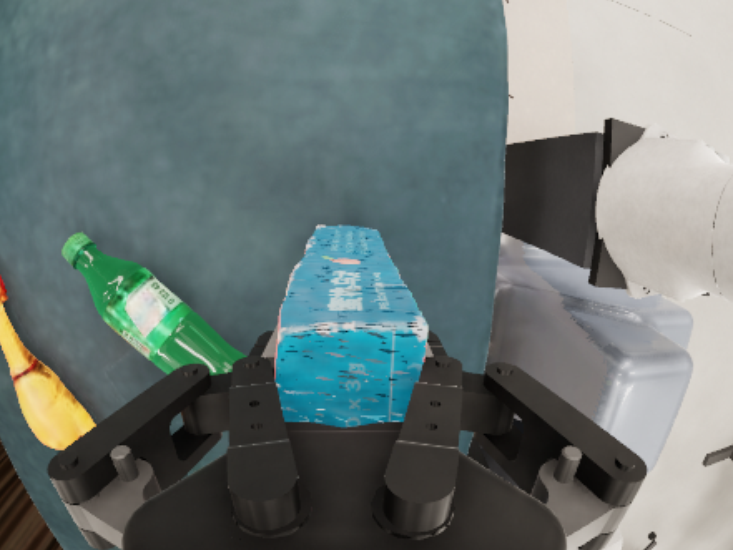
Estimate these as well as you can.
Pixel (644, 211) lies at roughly 28 cm from the camera.
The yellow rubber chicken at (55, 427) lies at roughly 32 cm from the camera.
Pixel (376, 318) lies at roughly 11 cm from the camera.
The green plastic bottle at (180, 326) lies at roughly 30 cm from the camera.
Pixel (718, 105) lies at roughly 99 cm from the camera.
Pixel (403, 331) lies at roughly 11 cm from the camera.
